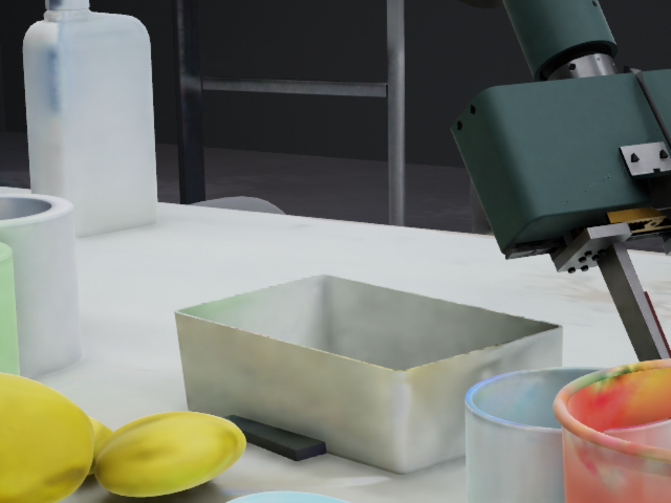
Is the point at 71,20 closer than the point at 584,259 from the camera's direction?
No

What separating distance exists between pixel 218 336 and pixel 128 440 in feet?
0.477

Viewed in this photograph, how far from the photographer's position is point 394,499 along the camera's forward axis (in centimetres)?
98.1

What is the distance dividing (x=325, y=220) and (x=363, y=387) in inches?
27.05

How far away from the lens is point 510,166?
95.3 cm

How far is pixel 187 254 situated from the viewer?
5.162 ft

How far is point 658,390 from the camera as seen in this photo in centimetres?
77.7

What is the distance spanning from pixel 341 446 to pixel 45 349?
264 mm

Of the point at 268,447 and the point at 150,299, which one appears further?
the point at 150,299

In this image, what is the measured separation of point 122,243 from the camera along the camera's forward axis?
162.1cm

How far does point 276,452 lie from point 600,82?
0.265m

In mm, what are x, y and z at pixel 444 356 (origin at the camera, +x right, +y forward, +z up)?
(64, 1147, -62)

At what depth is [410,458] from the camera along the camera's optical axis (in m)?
1.014

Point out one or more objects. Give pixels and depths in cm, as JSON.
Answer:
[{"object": "white bottle", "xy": [68, 125], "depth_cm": 162.5}, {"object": "open rectangular box", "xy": [407, 355], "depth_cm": 116.7}, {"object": "black rectangular block", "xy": [279, 445], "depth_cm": 105.2}]

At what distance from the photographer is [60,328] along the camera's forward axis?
1233 mm

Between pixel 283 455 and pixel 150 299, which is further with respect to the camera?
pixel 150 299

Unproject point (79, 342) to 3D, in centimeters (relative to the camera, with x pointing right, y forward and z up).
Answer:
(-16.6, 126.0, -5.9)

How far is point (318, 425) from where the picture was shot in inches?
41.43
